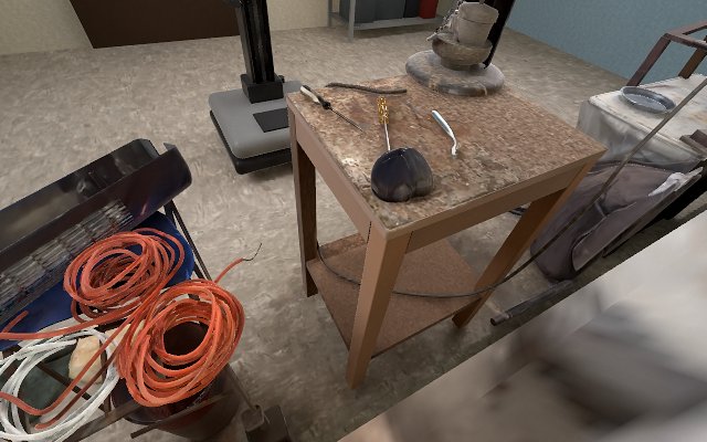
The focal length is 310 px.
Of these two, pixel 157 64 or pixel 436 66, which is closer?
pixel 436 66

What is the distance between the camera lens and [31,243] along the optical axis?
36.9 cm

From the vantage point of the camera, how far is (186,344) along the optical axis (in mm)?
730

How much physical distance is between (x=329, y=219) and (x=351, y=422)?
69.9 cm

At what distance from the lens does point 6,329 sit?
378 millimetres

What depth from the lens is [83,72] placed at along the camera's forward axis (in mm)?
1928

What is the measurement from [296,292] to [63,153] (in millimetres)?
1294

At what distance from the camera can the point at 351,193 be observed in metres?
0.416

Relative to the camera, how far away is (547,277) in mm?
1144

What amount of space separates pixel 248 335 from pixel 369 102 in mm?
742

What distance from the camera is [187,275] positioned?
1.534ft

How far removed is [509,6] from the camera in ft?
1.896

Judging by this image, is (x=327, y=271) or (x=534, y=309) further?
(x=534, y=309)

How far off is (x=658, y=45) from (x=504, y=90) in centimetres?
85.4

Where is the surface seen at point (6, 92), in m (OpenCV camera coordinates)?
(-1.891, -0.701, 1.714)

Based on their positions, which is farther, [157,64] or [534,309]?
[157,64]

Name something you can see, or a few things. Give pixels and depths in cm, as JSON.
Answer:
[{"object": "orange handled screwdriver", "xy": [384, 120], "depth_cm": 49.7}, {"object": "orange cable coil", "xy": [157, 271], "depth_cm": 40.1}, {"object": "white cable coil", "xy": [84, 416], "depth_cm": 33.4}]

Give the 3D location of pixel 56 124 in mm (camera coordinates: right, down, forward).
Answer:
(-1462, -477, 1553)
